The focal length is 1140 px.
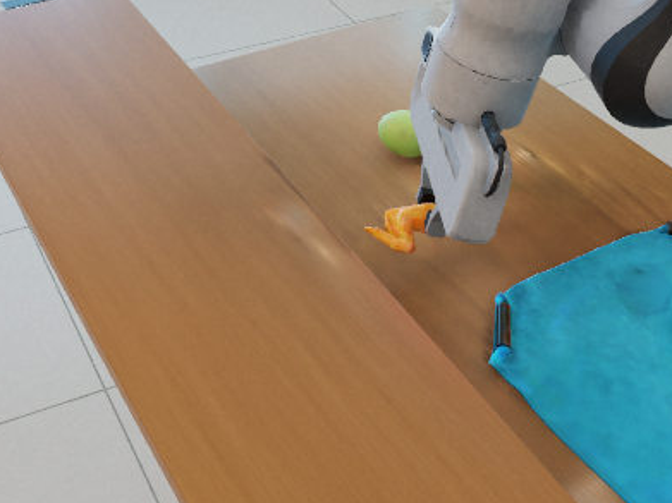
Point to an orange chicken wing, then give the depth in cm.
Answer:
(399, 220), 99.0 cm

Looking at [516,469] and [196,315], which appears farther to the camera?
[196,315]

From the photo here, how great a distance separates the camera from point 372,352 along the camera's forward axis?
0.761 m

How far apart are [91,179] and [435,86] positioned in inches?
11.24

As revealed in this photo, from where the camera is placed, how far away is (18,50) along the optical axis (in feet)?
3.525

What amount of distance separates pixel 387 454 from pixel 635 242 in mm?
456

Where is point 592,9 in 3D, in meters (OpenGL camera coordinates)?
(0.191, 0.181, -0.842)

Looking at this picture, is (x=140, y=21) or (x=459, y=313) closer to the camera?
(x=459, y=313)

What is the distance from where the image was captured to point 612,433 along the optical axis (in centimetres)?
87.3

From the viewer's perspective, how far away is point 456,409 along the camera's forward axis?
28.45 inches

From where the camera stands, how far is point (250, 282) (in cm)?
81.5

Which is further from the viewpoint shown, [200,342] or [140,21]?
[140,21]

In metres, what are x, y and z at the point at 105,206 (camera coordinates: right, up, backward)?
(-0.180, 0.035, -0.882)

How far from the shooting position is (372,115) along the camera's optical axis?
4.023ft

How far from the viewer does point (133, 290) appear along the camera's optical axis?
80.5 centimetres

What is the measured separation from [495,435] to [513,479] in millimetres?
35

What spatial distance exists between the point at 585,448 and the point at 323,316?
9.12 inches

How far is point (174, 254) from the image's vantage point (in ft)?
2.748
